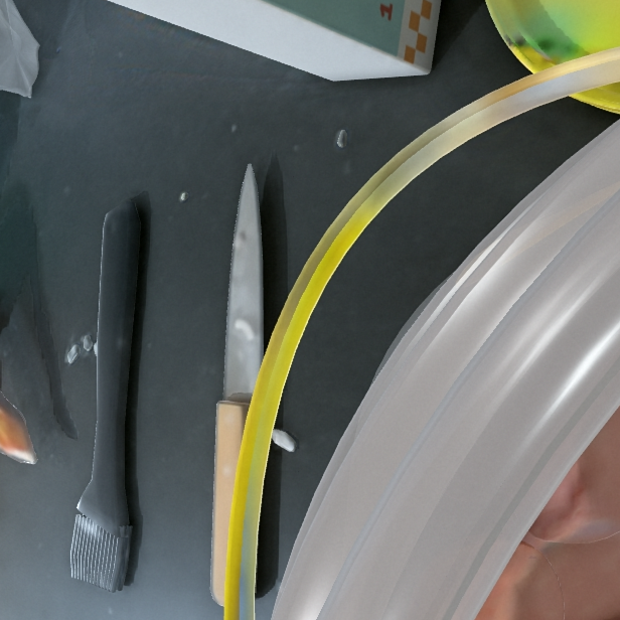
In this image, which is closer: point 572,115 or point 160,261?
=> Point 572,115.
In this image, which is closer: point 248,393 or the black basting brush at 109,547?
=> Point 248,393.
In this image, which is closer: point 127,604 or point 569,591?
=> Point 569,591.
In this image, which is closer: point 86,326 or point 242,0?
=> Point 242,0.
how far apart point 86,326 and the black basting brush at 109,547
=> 164 millimeters.
